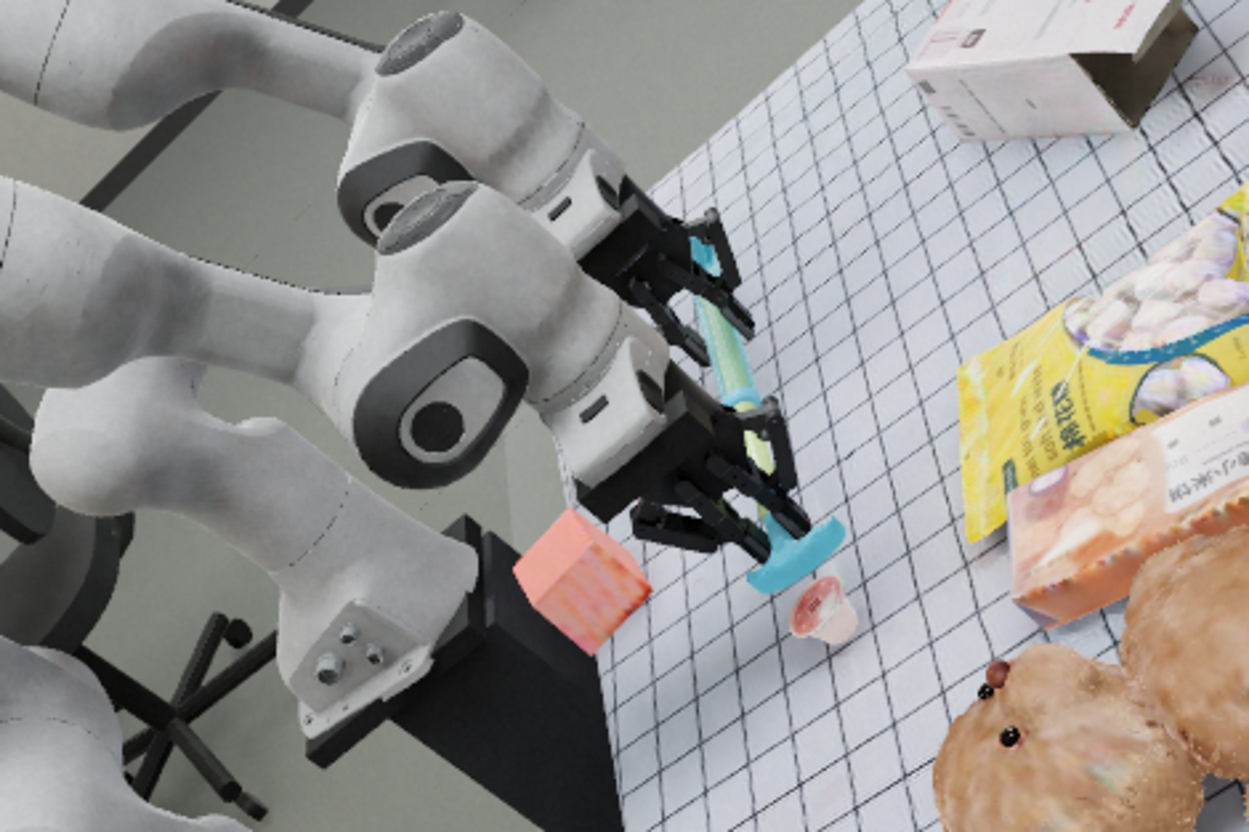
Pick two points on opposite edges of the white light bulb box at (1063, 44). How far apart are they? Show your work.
Real size ~ 21.8 cm
Opposite edges: (914, 53), (1193, 37)
Size in the image = sqrt((1193 - 914)**2 + (53 - 37)**2) = 279 px
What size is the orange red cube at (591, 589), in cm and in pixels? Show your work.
Real size ~ 9.5 cm
Opposite edges: (538, 540), (624, 619)
Size in the image = sqrt((624 - 538)**2 + (619 - 540)**2) = 117 px
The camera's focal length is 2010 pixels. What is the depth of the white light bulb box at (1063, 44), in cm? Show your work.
Distance from the camera = focal length * real size / size in the image = 2010 * 21.8 / 279 = 157.1 cm
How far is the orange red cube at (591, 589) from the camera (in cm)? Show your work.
Distance from the camera = focal length * real size / size in the image = 2010 * 9.5 / 117 = 163.2 cm
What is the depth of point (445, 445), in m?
1.191
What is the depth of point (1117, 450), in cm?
120.2
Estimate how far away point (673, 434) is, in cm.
120.7
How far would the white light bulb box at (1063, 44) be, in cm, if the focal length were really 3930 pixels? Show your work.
Distance from the camera = focal length * real size / size in the image = 3930 * 21.8 / 279 = 307.1 cm
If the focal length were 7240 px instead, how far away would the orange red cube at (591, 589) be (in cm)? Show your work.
Distance from the camera = focal length * real size / size in the image = 7240 * 9.5 / 117 = 587.9 cm
